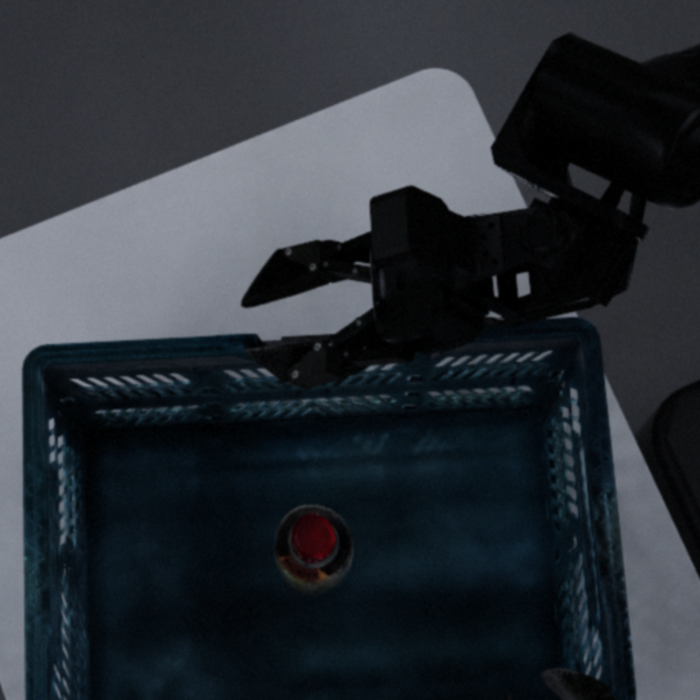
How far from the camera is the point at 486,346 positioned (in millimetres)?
1250

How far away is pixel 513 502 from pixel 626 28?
1178mm

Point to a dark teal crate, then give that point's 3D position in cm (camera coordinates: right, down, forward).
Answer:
(148,522), at (-17.7, 15.1, 142.5)

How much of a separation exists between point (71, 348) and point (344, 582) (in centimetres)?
35.1

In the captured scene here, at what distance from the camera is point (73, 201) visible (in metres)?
2.328

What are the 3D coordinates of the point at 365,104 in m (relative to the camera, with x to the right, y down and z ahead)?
(0.015, -0.232, 1.540)

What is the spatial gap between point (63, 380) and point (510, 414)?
41.5 centimetres

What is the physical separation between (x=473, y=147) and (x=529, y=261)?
54.5cm

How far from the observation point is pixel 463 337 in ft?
3.586

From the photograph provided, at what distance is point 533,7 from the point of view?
2416mm

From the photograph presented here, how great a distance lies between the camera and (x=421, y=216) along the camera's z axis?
0.979 meters

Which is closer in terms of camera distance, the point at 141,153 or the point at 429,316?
the point at 429,316

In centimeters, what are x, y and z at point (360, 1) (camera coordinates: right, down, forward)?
(1.5, -51.7, 241.5)

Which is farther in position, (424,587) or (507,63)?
(507,63)

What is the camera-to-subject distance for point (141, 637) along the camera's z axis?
1398 millimetres

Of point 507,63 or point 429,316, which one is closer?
point 429,316

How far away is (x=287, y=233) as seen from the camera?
1.504m

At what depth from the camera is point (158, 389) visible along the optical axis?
131.5 cm
